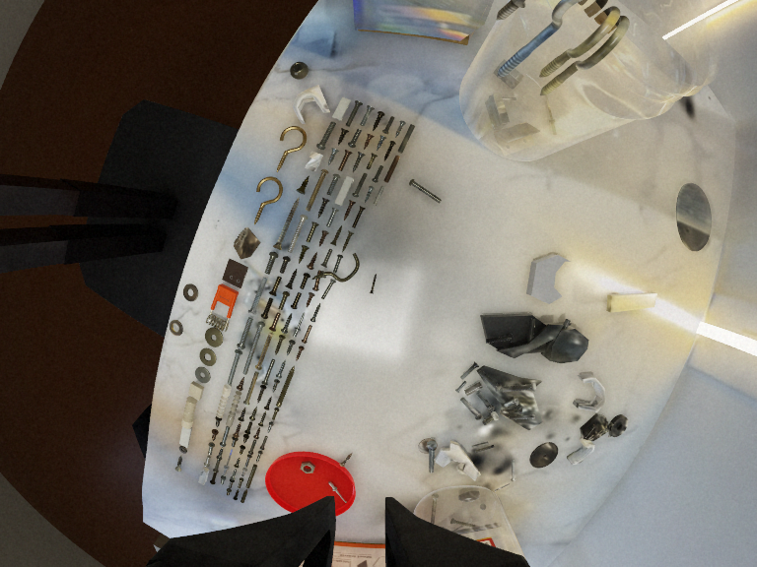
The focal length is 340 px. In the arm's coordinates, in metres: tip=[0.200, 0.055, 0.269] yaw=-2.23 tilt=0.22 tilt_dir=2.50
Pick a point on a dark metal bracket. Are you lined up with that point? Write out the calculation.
Dark metal bracket: at (569, 345)
Where the gripper would land: (370, 339)
Gap right in the image ≈ 0.195 m
Gap up in the image ≈ -0.005 m
Image right, in the arm's axes = (cos(yaw), sin(yaw)) = (cos(-2.23), sin(-2.23)) = (-0.612, -0.790)
Image up, in the arm's axes = (-sin(yaw), cos(yaw)) = (0.790, -0.612)
Move = gap right * image right + gap up * image up = 0.195 * (-0.612, -0.790) + (-0.005) * (0.790, -0.612) = (-0.123, -0.151) m
Goal = tip + move = (0.200, 0.055) + (-0.123, -0.151) = (0.077, -0.096) m
Length of the move = sqrt((-0.123)^2 + (-0.151)^2) = 0.195 m
Lined up (within 0.02 m)? 0.195 >= 0.02, so no
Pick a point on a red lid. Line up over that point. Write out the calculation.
Red lid: at (292, 496)
Where the gripper would land: (370, 339)
Gap right in the image ≈ -0.095 m
Gap up in the image ≈ -0.205 m
Image right, in the arm's axes = (cos(yaw), sin(yaw)) = (cos(-2.23), sin(-2.23)) = (-0.612, -0.790)
Image up, in the arm's axes = (-sin(yaw), cos(yaw)) = (0.790, -0.612)
Move = gap right * image right + gap up * image up = -0.095 * (-0.612, -0.790) + (-0.205) * (0.790, -0.612) = (-0.104, 0.201) m
Goal = tip + move = (0.200, 0.055) + (-0.104, 0.201) = (0.096, 0.256) m
Length of the move = sqrt((-0.104)^2 + 0.201^2) = 0.226 m
Already lined up (within 0.02 m)? 0.226 >= 0.02, so no
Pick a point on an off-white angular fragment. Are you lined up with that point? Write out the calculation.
Off-white angular fragment: at (451, 454)
Where the gripper would land: (370, 339)
Gap right in the image ≈ 0.085 m
Gap up in the image ≈ -0.129 m
Image right, in the arm's axes = (cos(yaw), sin(yaw)) = (cos(-2.23), sin(-2.23)) = (-0.612, -0.790)
Image up, in the arm's axes = (-sin(yaw), cos(yaw)) = (0.790, -0.612)
Move = gap right * image right + gap up * image up = 0.085 * (-0.612, -0.790) + (-0.129) * (0.790, -0.612) = (-0.154, 0.012) m
Goal = tip + move = (0.200, 0.055) + (-0.154, 0.012) = (0.046, 0.067) m
Length of the move = sqrt((-0.154)^2 + 0.012^2) = 0.154 m
Lined up (within 0.02 m)? 0.154 >= 0.02, so no
